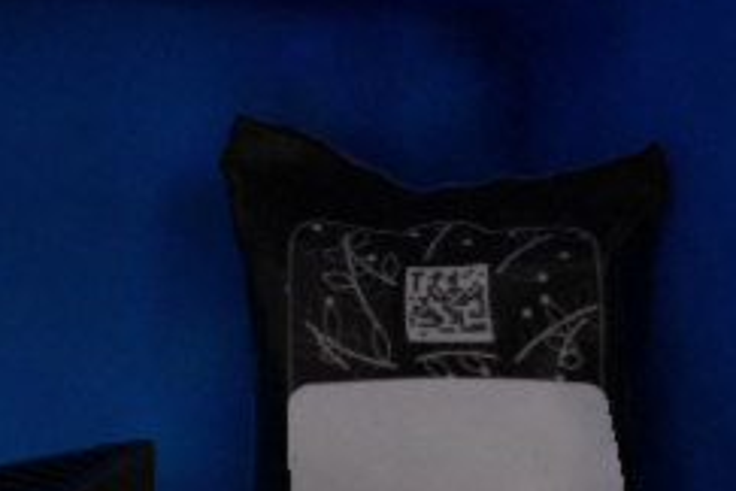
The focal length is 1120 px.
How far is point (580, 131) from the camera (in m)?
0.228
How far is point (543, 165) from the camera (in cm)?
23.8
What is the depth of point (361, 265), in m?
0.192
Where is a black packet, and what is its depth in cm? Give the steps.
Pixel: (434, 337)
Edge pixels: (245, 333), (626, 358)
Size in the image = sqrt((626 - 245)^2 + (358 - 333)^2) = 382 px
Real size ≈ 6.4 cm
Distance from the camera = focal length * real size / size in the image = 1120 * 6.4 / 382 = 18.8 cm
